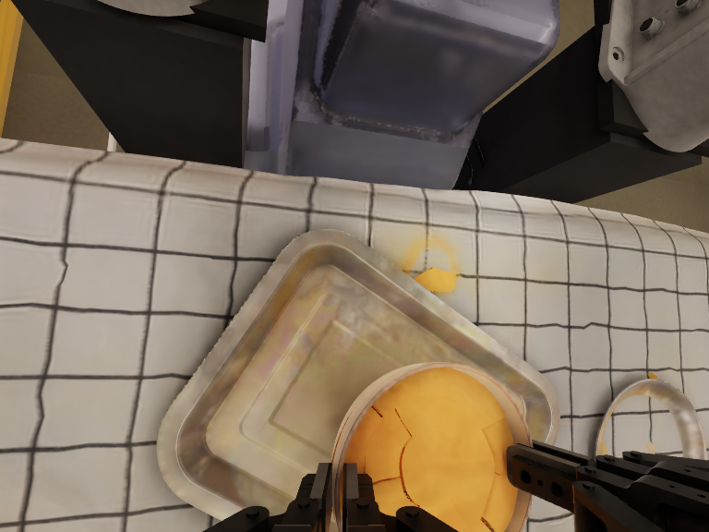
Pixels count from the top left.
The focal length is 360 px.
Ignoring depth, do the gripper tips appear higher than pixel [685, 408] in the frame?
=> No.
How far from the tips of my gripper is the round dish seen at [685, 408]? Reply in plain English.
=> The round dish seen at [685, 408] sits 36.7 cm from the gripper's fingertips.
